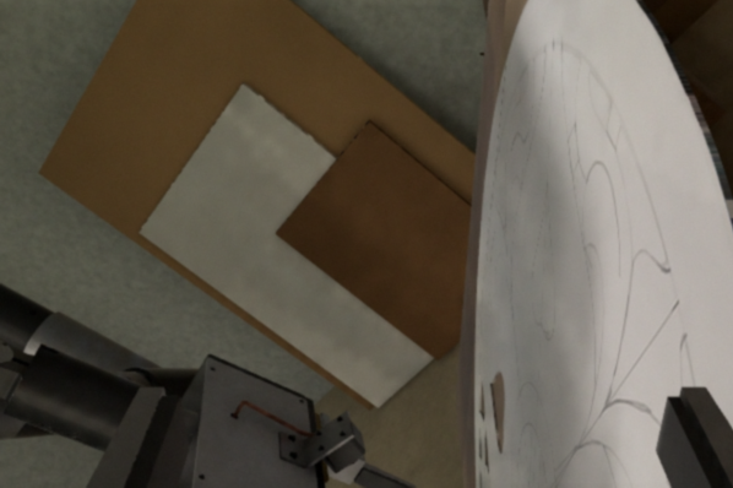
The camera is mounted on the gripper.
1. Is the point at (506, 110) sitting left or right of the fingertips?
right
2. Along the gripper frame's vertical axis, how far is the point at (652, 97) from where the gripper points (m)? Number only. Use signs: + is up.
0.014
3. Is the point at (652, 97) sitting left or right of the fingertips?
right
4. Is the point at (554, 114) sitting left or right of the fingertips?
right
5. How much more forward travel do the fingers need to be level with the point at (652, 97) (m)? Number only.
0.134
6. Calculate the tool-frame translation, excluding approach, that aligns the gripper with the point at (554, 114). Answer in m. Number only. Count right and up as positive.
[0.077, -0.038]
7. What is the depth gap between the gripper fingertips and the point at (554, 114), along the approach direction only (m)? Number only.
0.270
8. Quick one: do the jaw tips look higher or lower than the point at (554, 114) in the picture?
lower
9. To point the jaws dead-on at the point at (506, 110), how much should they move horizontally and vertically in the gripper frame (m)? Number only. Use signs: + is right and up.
[0.077, -0.089]
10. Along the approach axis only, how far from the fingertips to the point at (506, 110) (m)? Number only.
0.423
